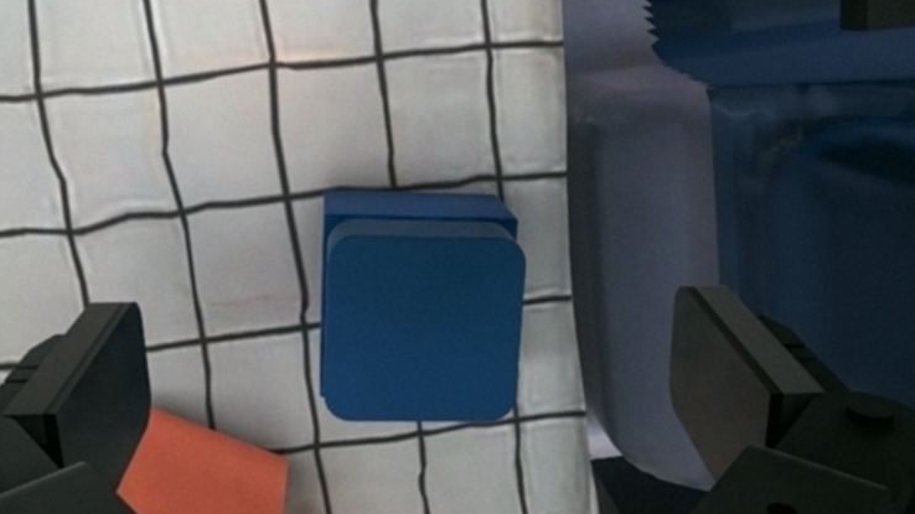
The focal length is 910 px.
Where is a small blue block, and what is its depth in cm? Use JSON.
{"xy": [425, 260], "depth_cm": 26.5}
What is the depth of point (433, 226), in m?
0.277
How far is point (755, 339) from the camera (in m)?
0.122
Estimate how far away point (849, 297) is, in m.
0.413
